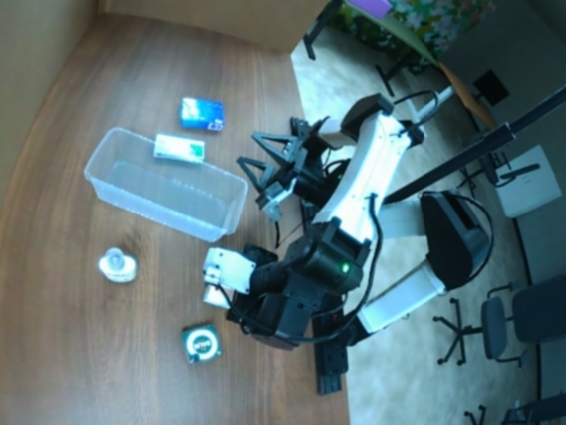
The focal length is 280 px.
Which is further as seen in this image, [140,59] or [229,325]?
[140,59]

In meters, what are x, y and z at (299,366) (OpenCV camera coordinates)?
(0.040, 0.350, 0.569)

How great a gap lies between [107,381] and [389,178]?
583 mm

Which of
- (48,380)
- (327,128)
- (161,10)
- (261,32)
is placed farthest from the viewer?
(261,32)

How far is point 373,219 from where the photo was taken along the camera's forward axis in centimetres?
30.7

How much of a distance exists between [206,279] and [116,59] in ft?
2.43

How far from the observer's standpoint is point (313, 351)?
23.59 inches

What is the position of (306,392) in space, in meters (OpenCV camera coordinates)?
(0.057, 0.413, 0.548)

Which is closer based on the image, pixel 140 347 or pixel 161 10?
pixel 140 347

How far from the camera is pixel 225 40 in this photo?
0.91 m

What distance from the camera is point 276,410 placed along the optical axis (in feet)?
1.64

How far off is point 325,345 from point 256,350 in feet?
0.51

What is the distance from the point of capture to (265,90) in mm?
878

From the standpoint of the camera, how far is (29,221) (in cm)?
40.7

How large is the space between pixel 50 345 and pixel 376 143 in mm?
644

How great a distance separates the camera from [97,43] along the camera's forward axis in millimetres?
639

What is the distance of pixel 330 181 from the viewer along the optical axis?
19.31 inches
